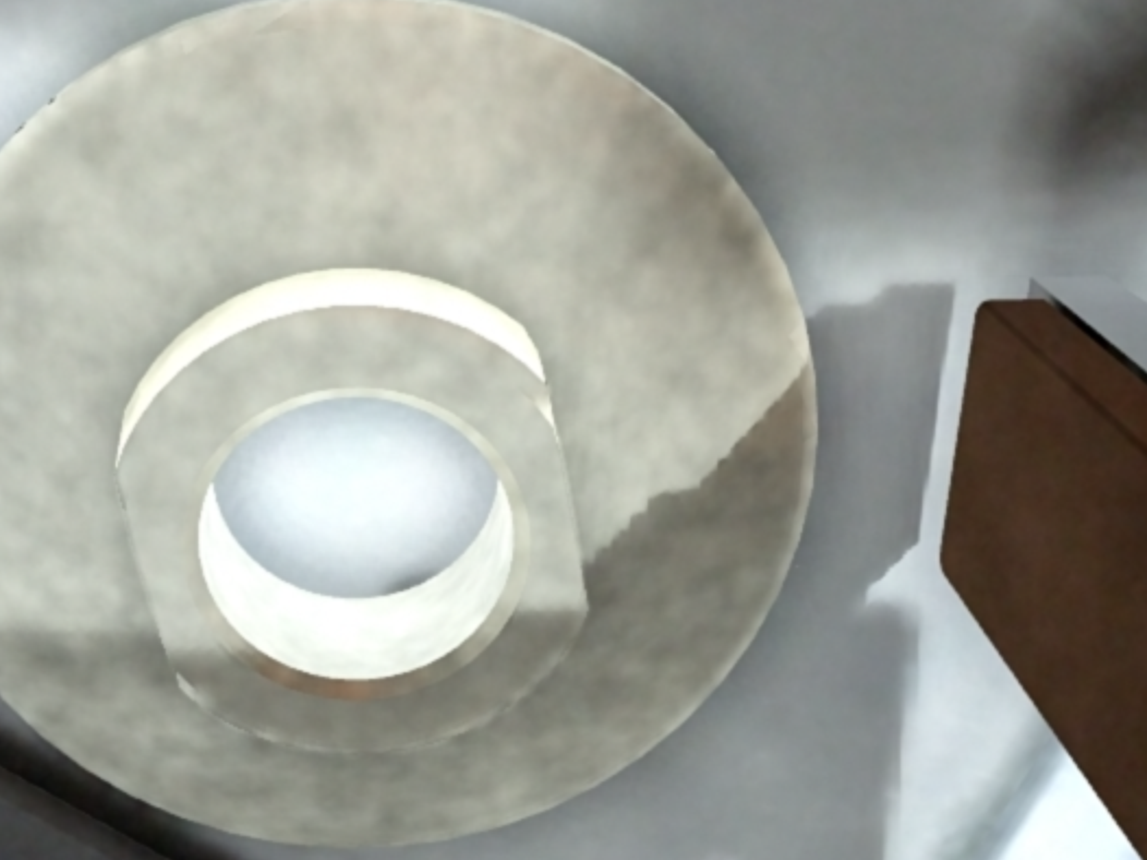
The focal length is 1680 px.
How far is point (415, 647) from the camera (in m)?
0.09
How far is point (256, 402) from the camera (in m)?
0.08
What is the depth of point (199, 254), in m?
0.09
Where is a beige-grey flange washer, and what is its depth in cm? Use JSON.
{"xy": [498, 236], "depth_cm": 8.6}
